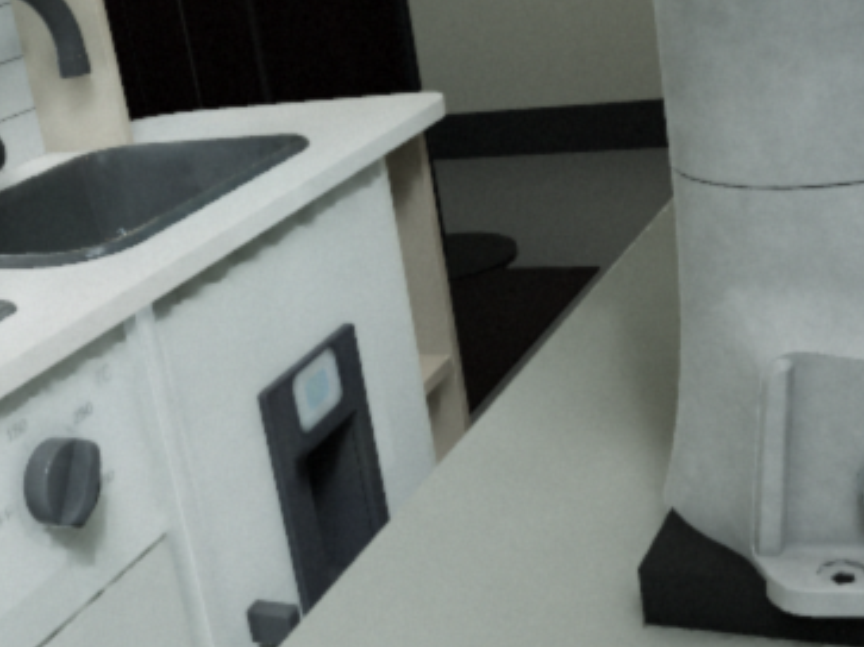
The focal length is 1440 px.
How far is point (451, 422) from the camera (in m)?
1.050
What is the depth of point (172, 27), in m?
2.174
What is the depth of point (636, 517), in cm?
61.5
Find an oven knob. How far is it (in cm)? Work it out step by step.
Position in the image: (58, 484)
Edges: (63, 437), (63, 527)
Size in pixels = 527 − 437 = 90 px
True size ≈ 3.8 cm
Depth = focal length × true size ÷ size in pixels = 1440 × 3.8 ÷ 90 = 60.8 cm
